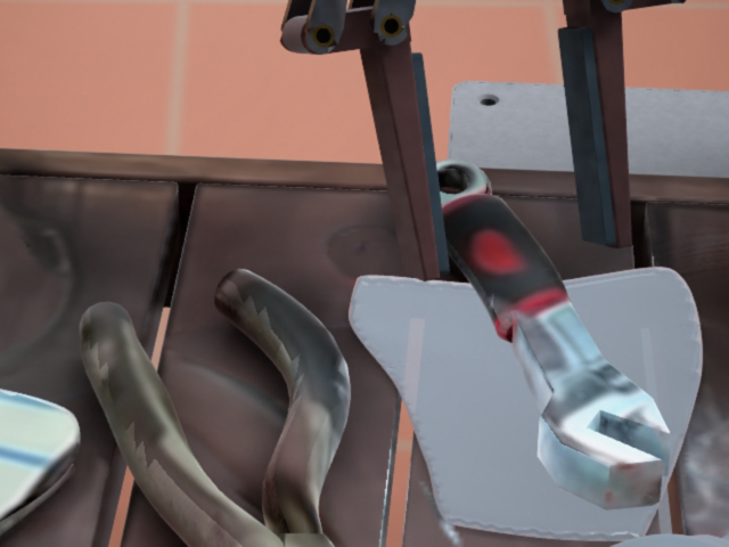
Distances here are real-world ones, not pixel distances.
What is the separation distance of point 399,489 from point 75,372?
1.125m

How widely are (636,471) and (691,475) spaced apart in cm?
2.8

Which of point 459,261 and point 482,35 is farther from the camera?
point 482,35

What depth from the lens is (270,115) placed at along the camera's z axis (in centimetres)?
223.4

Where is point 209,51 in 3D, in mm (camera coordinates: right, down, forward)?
(-140, -199, 2326)

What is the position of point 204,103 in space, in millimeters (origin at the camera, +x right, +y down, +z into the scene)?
(-139, -148, 2251)

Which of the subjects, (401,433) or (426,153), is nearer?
(426,153)

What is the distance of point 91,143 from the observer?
7.194ft

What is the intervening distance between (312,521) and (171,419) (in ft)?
0.181

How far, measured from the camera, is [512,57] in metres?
2.325

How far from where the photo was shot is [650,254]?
2.466 feet

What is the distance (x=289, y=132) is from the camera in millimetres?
2211

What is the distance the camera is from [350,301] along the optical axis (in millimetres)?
727

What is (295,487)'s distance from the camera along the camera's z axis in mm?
625

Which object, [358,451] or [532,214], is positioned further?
[532,214]

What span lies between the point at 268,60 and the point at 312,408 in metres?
1.676

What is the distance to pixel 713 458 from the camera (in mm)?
670
